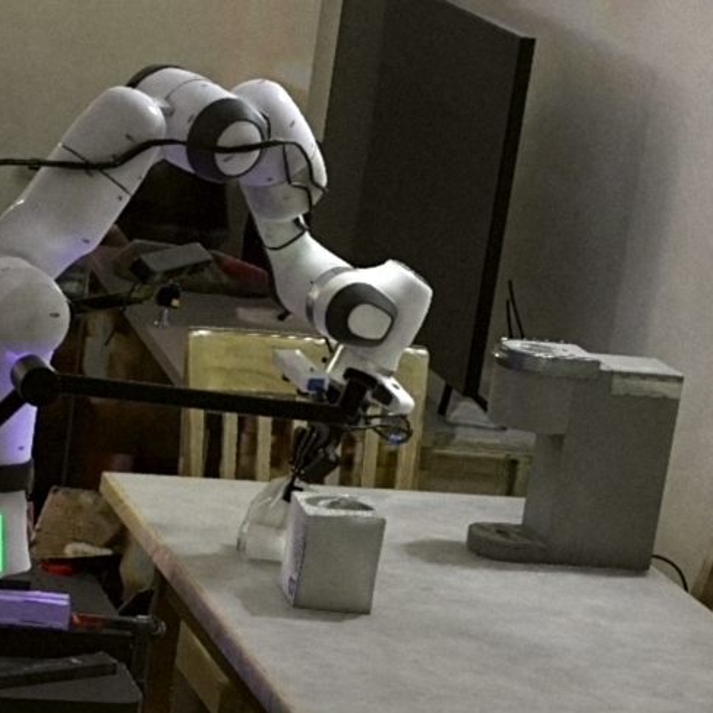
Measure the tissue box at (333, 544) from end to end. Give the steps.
Physical span ≈ 15.6 cm
Edges: (323, 610), (341, 495)
Apparent span = √((341 − 323)² + (610 − 495)²) = 116 px
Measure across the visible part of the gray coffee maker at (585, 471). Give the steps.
Physical span ≈ 31.5 cm
Edges: (583, 350), (588, 566)
Apparent span = √((588 − 583)² + (566 − 350)²) = 216 px
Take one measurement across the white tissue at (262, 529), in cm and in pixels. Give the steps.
Physical span ≈ 10.7 cm
Edges: (259, 559), (268, 483)
Apparent span = √((268 − 259)² + (559 − 483)²) = 77 px
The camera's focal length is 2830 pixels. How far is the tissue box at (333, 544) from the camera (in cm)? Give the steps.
Distance from the camera = focal length × physical span ÷ apparent span = 2830 × 15.6 ÷ 116 = 380.6 cm
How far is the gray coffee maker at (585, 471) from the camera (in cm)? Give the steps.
Distance from the camera = focal length × physical span ÷ apparent span = 2830 × 31.5 ÷ 216 = 412.7 cm
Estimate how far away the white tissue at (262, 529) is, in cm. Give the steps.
Distance from the camera = focal length × physical span ÷ apparent span = 2830 × 10.7 ÷ 77 = 393.3 cm
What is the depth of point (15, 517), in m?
3.508
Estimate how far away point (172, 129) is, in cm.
346.8
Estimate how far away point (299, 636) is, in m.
3.586
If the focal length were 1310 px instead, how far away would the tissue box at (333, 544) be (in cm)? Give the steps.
Distance from the camera = focal length × physical span ÷ apparent span = 1310 × 15.6 ÷ 116 = 176.2 cm
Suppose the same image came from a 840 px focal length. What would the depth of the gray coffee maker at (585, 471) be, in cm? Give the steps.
Distance from the camera = focal length × physical span ÷ apparent span = 840 × 31.5 ÷ 216 = 122.5 cm
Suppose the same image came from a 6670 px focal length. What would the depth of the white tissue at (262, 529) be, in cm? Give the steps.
Distance from the camera = focal length × physical span ÷ apparent span = 6670 × 10.7 ÷ 77 = 926.9 cm
